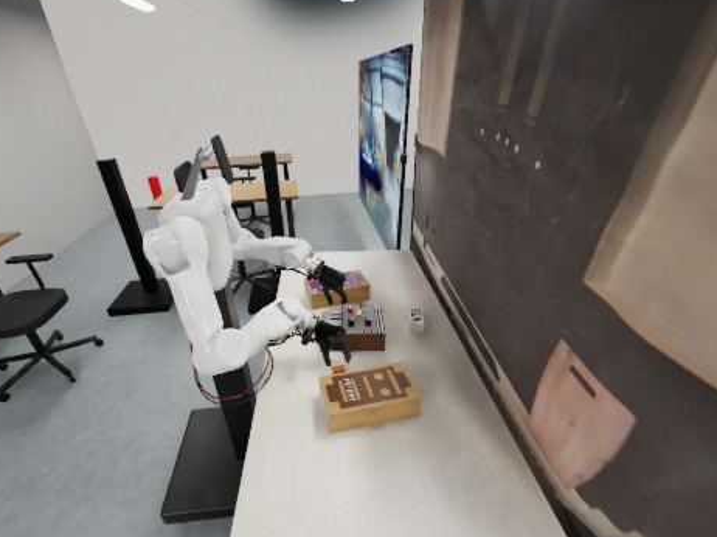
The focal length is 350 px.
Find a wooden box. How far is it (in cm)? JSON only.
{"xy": [391, 412], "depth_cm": 98.4}
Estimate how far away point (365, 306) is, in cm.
137.9
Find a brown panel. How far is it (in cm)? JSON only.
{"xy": [332, 393], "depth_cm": 100.2}
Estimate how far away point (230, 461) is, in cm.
157.5
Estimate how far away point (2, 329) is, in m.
1.965
